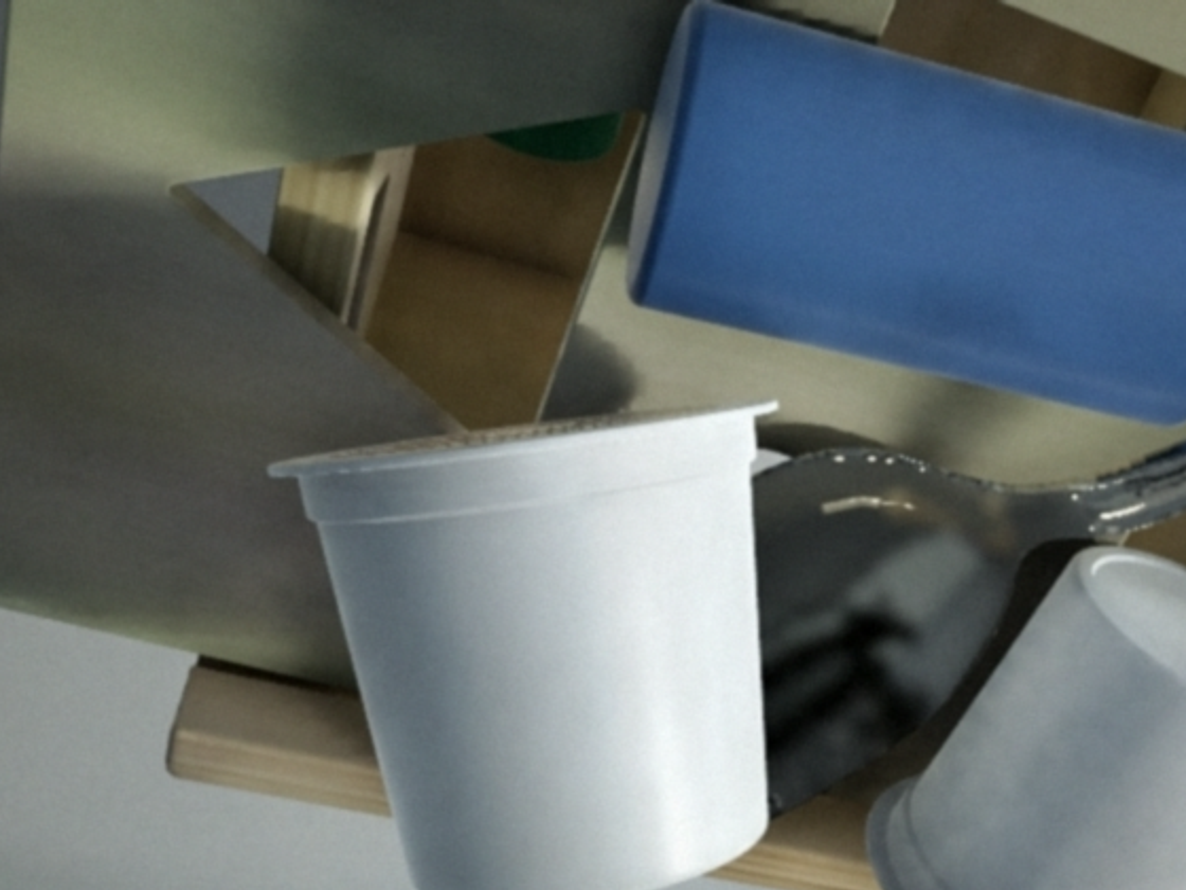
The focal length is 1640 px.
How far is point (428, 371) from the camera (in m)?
0.275
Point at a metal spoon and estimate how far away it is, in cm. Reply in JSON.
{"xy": [856, 630], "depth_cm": 21.2}
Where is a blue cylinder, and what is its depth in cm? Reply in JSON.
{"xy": [769, 132], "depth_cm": 14.2}
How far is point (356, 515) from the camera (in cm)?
14.7
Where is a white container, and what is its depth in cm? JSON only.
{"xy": [1076, 761], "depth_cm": 18.4}
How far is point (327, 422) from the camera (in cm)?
18.7
